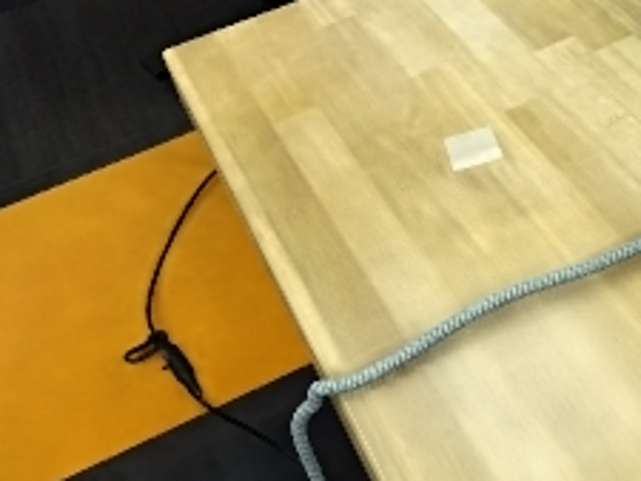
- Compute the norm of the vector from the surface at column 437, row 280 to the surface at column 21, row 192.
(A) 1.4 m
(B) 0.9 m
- (A)
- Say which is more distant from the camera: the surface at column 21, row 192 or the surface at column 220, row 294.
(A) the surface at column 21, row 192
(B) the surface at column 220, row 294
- (A)
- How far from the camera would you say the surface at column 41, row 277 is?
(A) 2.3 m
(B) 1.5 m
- (B)
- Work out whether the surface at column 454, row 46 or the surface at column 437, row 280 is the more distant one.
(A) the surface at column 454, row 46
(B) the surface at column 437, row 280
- (A)
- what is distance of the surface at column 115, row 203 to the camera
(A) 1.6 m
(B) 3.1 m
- (A)
